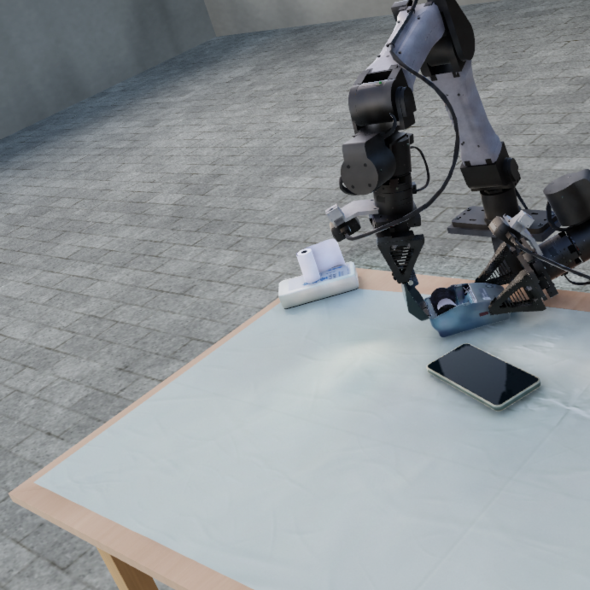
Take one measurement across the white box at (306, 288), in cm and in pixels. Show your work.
Real size ≈ 14.8 cm
Edges: (278, 296), (357, 274)
Apparent size = √((357 - 278)² + (296 - 274)²) = 82 px
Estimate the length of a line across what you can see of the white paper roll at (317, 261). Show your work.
Real size ≈ 8.3 cm
Edges: (300, 268), (341, 253)
Apparent size = √((341 - 300)² + (268 - 253)²) = 44 px
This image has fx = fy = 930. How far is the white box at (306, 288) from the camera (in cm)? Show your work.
Depth = focal length × real size / apparent size = 930 × 14.8 / 82 = 167.9 cm
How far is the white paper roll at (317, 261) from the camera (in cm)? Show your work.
Depth = focal length × real size / apparent size = 930 × 8.3 / 44 = 175.4 cm
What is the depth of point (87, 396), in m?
2.786
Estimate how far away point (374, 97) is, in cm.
127.4
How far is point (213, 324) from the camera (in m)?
2.970
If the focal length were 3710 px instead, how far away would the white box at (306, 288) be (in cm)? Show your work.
Depth = focal length × real size / apparent size = 3710 × 14.8 / 82 = 669.6 cm
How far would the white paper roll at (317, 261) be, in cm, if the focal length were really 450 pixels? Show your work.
Depth = focal length × real size / apparent size = 450 × 8.3 / 44 = 84.9 cm
